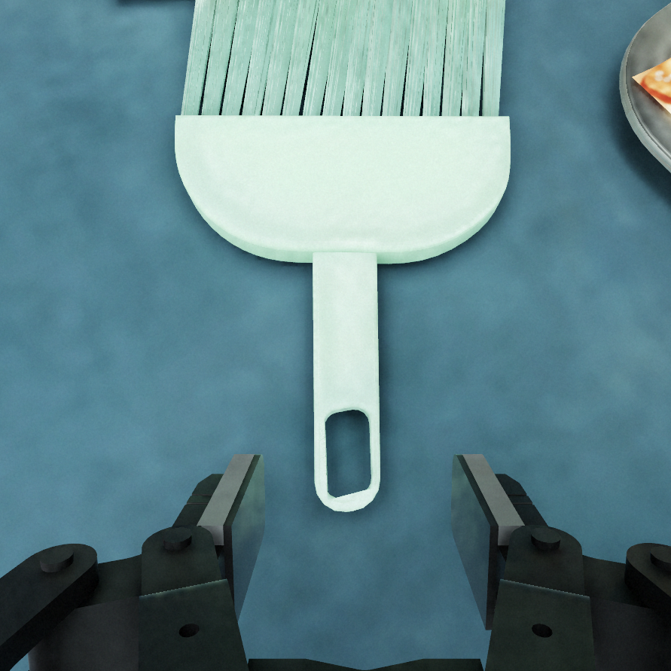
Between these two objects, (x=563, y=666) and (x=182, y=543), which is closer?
(x=563, y=666)

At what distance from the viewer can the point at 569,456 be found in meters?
0.185

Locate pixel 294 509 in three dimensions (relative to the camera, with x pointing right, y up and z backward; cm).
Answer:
(-1.3, -5.4, -18.3)

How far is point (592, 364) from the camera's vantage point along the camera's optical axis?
0.192m

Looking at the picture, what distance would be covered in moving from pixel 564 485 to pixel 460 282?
0.242 feet

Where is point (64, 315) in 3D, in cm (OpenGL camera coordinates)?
(-9.2, 0.7, -19.9)

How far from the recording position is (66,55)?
223 mm

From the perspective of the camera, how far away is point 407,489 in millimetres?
184

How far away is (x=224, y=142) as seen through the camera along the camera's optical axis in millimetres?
196

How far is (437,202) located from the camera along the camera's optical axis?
18.9cm

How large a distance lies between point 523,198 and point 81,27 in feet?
0.597

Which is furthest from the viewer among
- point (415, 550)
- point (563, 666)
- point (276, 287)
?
point (276, 287)

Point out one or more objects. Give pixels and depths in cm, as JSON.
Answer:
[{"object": "light green hand brush", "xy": [351, 177], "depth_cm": 19.2}]

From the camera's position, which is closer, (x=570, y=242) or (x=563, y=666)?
(x=563, y=666)

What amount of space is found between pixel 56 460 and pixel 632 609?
166mm

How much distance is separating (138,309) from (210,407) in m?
0.042

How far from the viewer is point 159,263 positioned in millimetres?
203

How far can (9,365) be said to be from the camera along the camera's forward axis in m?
0.196
